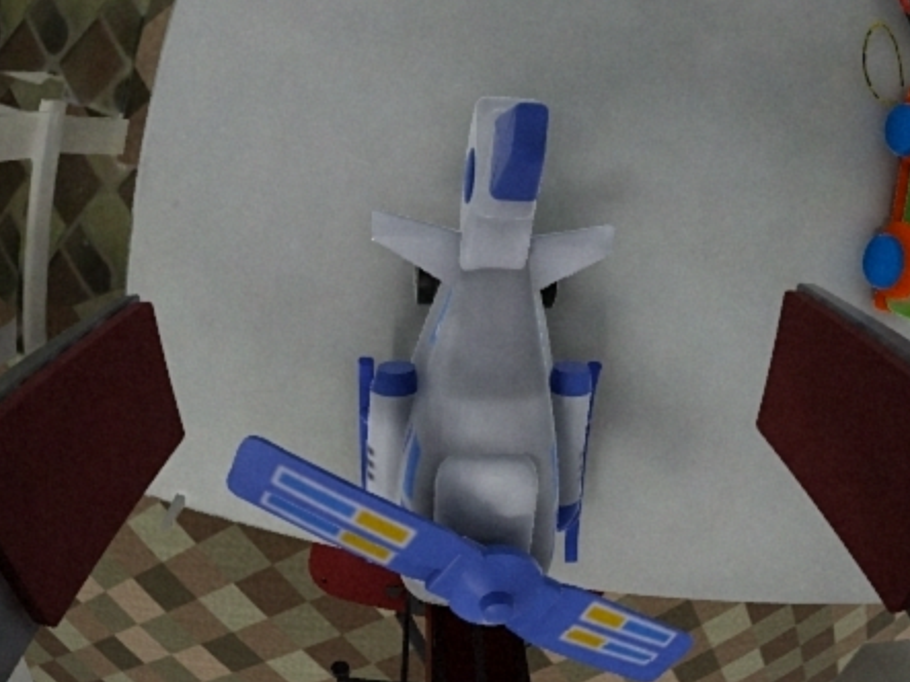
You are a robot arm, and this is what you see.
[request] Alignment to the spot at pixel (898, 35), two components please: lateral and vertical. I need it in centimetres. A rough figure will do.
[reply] right by 22 cm, up by 10 cm
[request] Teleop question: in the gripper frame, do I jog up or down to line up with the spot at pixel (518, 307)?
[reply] down
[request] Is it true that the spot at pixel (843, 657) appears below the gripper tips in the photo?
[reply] yes
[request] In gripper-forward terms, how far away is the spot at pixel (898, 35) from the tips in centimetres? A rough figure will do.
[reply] roughly 17 cm
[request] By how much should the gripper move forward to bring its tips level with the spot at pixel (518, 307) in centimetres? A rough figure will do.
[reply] roughly 9 cm
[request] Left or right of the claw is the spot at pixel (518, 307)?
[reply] right
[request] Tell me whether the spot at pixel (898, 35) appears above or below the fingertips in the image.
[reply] above
